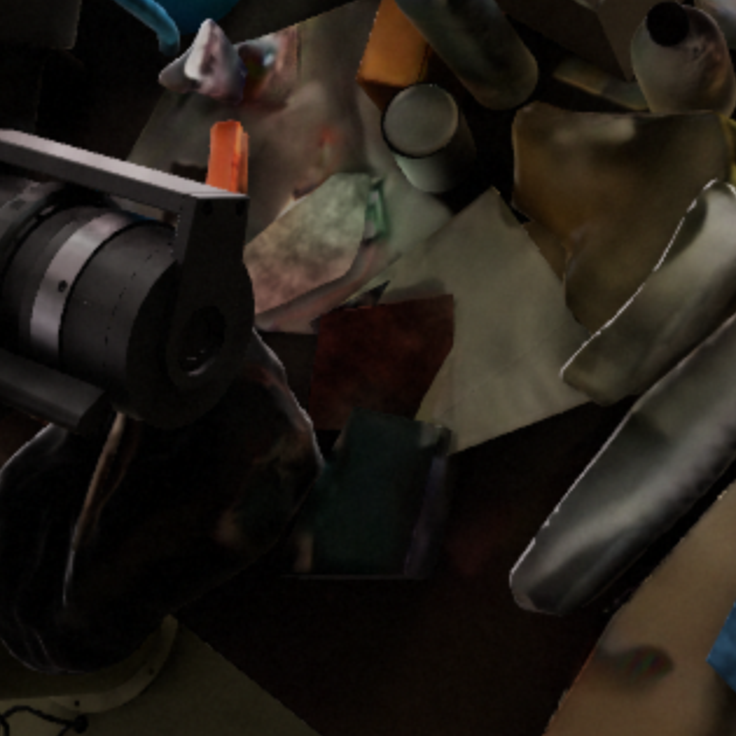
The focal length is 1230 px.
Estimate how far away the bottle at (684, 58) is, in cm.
78.3
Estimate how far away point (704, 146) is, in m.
0.758
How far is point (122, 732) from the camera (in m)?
1.229
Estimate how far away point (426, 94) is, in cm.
82.3
